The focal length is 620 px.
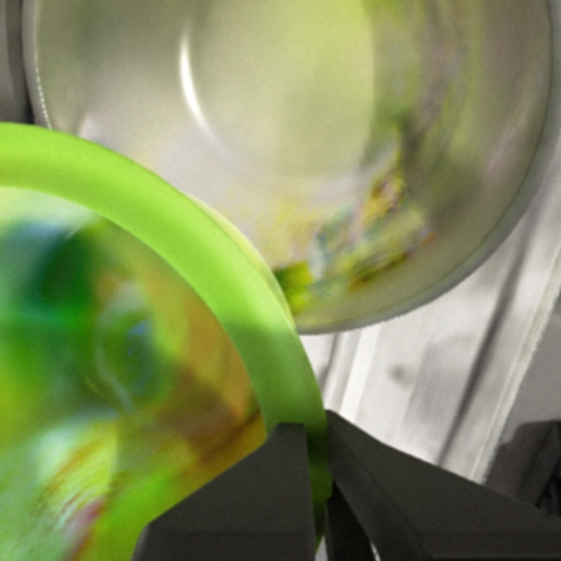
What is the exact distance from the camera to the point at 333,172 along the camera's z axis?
27.0 cm

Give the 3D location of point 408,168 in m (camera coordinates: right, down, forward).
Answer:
(0.052, -0.045, 0.252)

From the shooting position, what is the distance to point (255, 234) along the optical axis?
0.27 metres

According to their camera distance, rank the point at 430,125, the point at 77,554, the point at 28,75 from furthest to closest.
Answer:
the point at 430,125
the point at 28,75
the point at 77,554

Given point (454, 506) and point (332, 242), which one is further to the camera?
point (332, 242)

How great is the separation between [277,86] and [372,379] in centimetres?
14.2

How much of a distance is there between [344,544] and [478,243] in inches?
4.52

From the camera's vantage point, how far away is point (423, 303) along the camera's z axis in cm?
21.7

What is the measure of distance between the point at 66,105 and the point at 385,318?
14.6 cm

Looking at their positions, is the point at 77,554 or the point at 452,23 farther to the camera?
the point at 452,23

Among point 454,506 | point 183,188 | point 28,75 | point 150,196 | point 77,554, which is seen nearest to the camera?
point 454,506

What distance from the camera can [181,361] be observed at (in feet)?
0.67

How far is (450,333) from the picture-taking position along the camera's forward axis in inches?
10.85

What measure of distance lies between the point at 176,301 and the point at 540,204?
5.85 inches

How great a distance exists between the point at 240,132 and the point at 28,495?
0.17 m

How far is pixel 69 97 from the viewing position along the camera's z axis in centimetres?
23.7

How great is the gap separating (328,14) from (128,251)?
5.00 inches

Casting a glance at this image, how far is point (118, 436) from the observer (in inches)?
8.37

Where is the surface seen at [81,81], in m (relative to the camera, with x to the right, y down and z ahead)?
(-0.078, -0.078, 0.240)

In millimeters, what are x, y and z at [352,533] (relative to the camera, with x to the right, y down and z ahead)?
(14, 49, 124)

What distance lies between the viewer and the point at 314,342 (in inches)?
11.97

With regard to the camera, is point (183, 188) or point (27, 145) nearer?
point (27, 145)

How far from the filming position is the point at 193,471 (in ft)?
0.66
